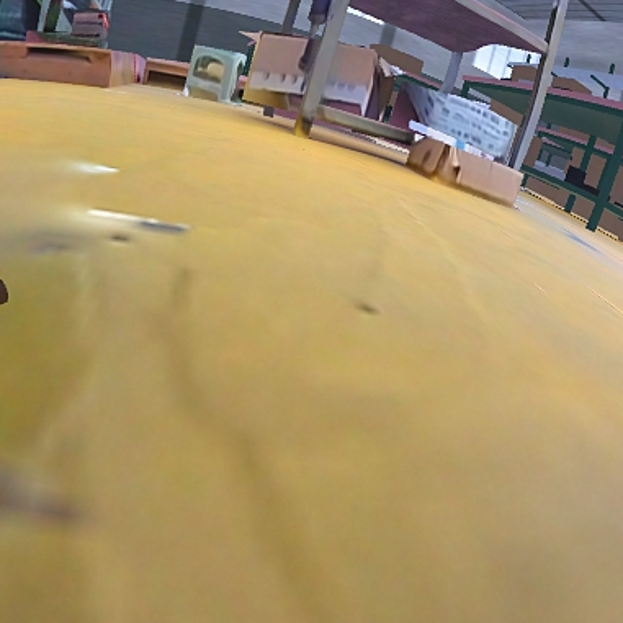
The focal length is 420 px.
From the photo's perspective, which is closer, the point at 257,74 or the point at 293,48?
the point at 293,48

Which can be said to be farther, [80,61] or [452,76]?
[452,76]

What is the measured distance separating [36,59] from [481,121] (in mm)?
1753

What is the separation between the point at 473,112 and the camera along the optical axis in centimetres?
127.8

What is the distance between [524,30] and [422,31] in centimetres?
58.7

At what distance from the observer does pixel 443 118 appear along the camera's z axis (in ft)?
4.218

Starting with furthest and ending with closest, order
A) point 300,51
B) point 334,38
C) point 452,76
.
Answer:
point 452,76, point 300,51, point 334,38

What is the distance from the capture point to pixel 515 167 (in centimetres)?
141.7

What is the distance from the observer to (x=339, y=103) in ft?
4.044

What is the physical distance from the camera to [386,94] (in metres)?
1.393

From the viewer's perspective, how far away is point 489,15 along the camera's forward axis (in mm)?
1077

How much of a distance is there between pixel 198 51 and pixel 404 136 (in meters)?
1.225

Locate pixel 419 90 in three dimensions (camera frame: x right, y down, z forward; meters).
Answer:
(0.379, -0.730, 1.241)

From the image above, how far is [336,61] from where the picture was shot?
1181mm

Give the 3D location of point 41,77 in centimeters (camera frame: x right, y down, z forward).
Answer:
(-108.2, -93.9, 125.2)

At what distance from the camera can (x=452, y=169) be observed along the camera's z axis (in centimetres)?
111.0

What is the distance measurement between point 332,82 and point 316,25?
238 mm

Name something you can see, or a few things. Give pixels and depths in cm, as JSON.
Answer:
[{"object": "pale green plastic stool", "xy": [211, 79], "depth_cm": 180.1}, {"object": "small cardboard box", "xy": [478, 165], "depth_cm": 112.4}]
